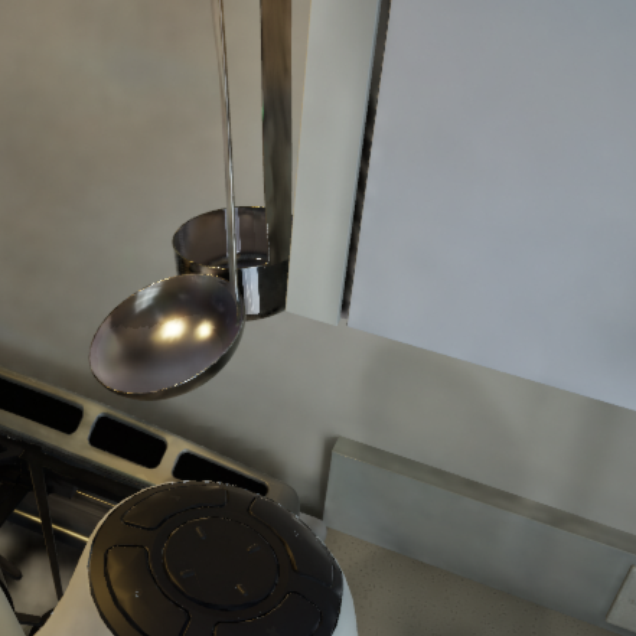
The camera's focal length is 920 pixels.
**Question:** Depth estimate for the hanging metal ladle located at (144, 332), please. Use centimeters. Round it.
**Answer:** About 49 centimetres

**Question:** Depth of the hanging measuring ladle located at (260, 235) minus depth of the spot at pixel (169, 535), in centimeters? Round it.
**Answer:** About 30 centimetres

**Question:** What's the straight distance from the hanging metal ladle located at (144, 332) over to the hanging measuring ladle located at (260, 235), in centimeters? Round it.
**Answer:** About 10 centimetres

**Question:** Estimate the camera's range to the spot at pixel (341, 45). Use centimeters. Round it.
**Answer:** About 26 centimetres

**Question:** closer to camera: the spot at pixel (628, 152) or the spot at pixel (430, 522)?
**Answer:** The spot at pixel (628, 152)

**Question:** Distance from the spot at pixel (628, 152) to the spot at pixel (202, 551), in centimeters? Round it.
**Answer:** About 16 centimetres

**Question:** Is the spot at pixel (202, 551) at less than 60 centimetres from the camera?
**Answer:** Yes

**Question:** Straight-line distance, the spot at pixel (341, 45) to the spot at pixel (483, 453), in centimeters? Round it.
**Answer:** About 57 centimetres

